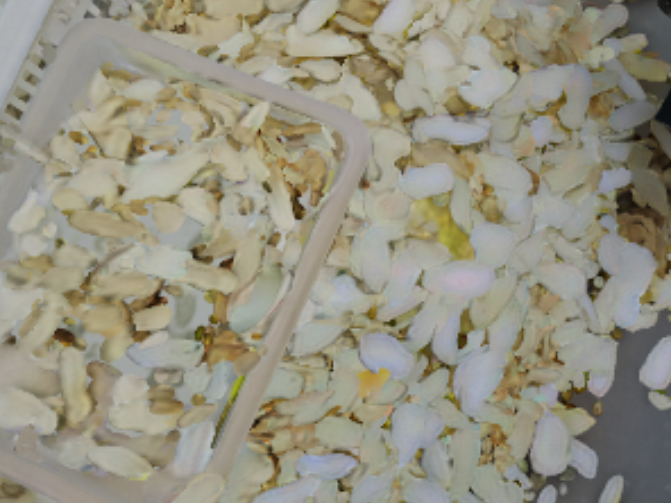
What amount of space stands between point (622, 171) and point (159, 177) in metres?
0.282

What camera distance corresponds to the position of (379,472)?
0.780 m

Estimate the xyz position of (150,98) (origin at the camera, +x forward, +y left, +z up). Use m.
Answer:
(0.804, 0.112, 0.093)

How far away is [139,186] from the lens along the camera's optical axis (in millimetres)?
771

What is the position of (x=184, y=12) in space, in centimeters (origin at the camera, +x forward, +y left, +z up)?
(85.4, 9.7, 15.4)

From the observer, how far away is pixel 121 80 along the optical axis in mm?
821

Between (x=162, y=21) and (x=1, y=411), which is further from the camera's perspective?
(x=162, y=21)

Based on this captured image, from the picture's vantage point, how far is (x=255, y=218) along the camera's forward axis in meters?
0.754

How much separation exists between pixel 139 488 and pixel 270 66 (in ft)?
0.862

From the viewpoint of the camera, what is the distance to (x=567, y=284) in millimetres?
791

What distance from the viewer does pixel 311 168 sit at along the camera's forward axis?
773 millimetres

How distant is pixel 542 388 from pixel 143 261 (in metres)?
0.256

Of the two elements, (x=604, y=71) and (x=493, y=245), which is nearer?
(x=493, y=245)

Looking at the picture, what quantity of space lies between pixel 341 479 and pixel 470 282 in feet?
0.487

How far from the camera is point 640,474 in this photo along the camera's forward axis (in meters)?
0.801

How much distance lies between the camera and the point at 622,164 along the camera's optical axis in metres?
0.819

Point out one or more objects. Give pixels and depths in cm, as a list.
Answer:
- plastic tray (298, 109): 77.3 cm
